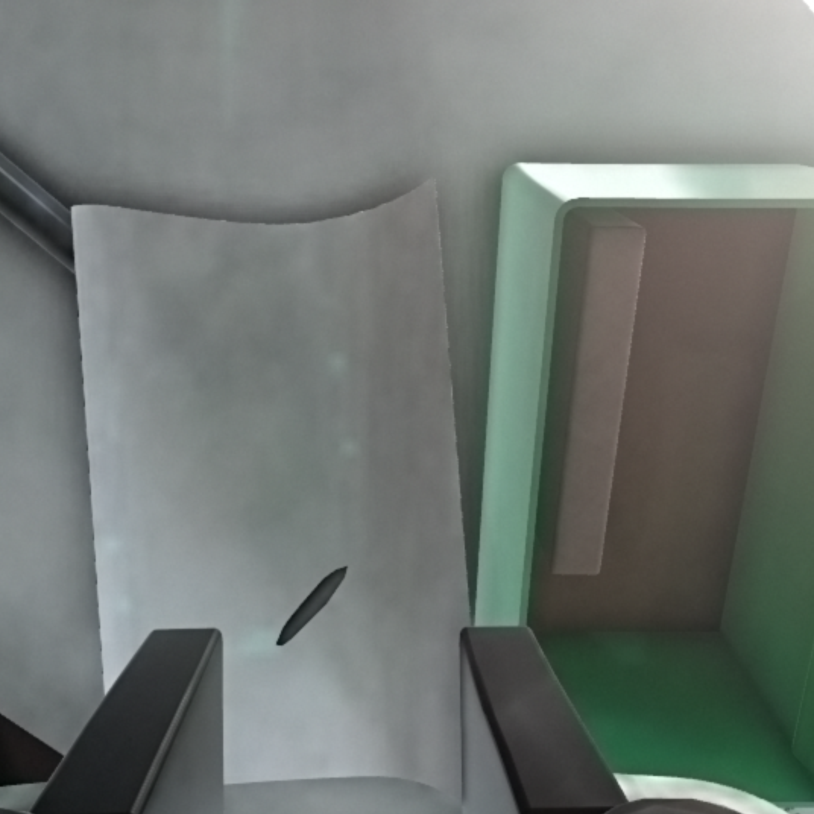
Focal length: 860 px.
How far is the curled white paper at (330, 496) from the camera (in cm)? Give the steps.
Physical size ≈ 9.0 cm
Endpoints: (91, 513), (459, 488)
Size in pixels = √((459 − 91)² + (513 − 488)²) = 369 px
Distance from the camera = focal length × physical size ÷ size in pixels = 860 × 9.0 ÷ 369 = 21.0 cm
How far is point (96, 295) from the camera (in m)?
0.207
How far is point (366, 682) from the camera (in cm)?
24.4
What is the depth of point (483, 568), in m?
0.237
